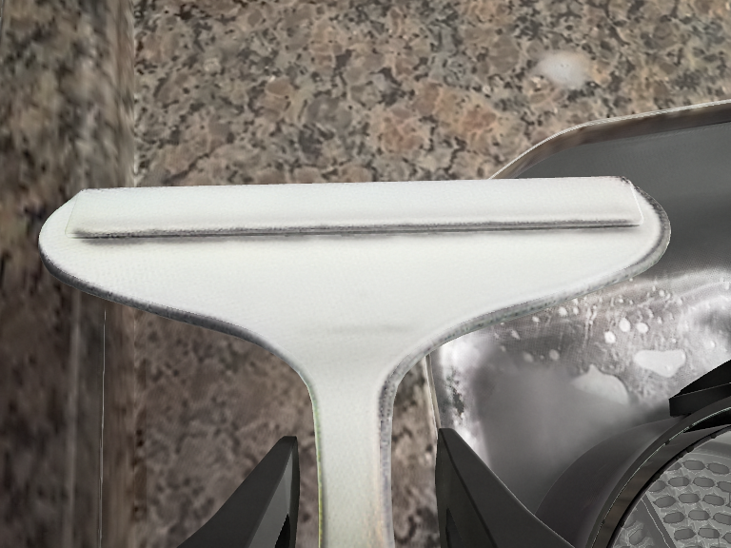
[request] Could you estimate how far the surface at (364, 484) is from the camera? In cm, please. Reply in plain English.
[reply] The distance from the camera to the surface at (364, 484) is 9 cm.
[request] Can you tell me which is farther away, the white squeegee located at (329, 299) or the steel sink located at (615, 128)? Reply in plain English.
[reply] Of the pair the white squeegee located at (329, 299) and the steel sink located at (615, 128), the one farther out is the steel sink.
[request] quick q: the surface at (291, 275) under 4.9 cm from the cam? True or false?
[reply] false
